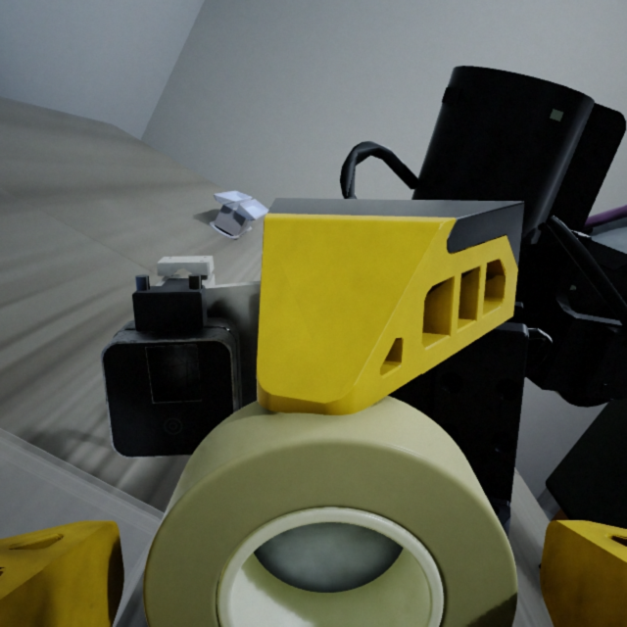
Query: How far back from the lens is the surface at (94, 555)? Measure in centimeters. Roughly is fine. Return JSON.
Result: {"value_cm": 8}
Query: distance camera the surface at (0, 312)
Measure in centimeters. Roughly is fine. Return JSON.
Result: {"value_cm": 42}
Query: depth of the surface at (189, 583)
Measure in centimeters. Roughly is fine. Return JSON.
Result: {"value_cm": 7}
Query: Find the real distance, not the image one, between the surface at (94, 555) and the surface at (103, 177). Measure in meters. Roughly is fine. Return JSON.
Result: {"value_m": 1.06}
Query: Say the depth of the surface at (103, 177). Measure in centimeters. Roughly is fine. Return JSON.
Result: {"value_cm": 101}
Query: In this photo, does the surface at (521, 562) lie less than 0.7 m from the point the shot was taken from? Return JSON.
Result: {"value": true}
